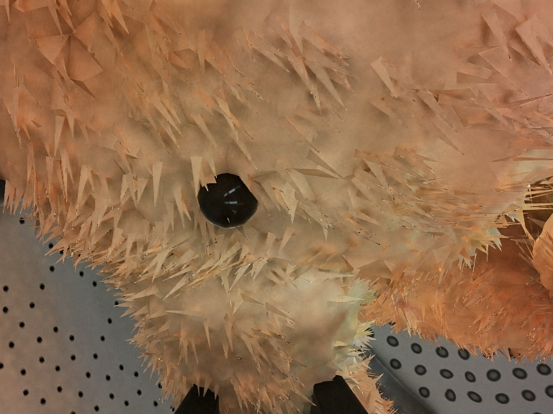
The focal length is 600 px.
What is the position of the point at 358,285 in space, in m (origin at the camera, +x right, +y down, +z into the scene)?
(0.012, 0.011, 0.088)

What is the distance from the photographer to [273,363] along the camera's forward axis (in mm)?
87

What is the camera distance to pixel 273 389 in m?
0.088

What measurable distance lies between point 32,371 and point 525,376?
283 mm

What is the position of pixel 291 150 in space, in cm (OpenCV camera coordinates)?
(0.2, -0.6, 6.1)

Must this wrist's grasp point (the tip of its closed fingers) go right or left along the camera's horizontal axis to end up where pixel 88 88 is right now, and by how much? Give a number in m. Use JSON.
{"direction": "left", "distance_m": 0.017}

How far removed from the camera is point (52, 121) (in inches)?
2.54

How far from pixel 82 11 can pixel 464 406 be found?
40.1 centimetres

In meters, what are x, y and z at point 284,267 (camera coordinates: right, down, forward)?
(0.001, 0.008, 0.078)

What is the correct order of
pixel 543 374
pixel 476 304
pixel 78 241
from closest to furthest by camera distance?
pixel 78 241, pixel 476 304, pixel 543 374

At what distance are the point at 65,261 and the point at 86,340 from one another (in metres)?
0.042

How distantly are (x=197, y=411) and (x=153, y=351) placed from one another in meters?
0.016

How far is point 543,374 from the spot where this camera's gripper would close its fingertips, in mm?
305

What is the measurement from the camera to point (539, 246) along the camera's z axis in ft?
0.323

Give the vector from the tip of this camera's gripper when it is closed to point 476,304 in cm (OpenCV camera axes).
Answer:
(4.4, -1.2, 1.6)

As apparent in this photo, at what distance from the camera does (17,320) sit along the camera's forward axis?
27.5 centimetres

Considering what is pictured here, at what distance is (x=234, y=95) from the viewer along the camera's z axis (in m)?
0.055

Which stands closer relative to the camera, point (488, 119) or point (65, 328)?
point (488, 119)

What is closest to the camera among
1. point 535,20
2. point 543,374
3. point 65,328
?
point 535,20

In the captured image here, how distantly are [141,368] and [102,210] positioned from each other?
27.3 centimetres

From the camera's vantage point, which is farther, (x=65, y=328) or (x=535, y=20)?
(x=65, y=328)

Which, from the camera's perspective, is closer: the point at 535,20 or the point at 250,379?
the point at 535,20

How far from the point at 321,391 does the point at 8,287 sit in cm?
22.7

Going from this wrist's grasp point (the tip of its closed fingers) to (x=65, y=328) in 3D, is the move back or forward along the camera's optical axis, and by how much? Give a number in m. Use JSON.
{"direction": "forward", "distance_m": 0.183}

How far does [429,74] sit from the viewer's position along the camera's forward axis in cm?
5.6

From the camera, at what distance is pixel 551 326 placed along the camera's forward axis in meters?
0.126

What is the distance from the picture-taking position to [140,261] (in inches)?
3.22
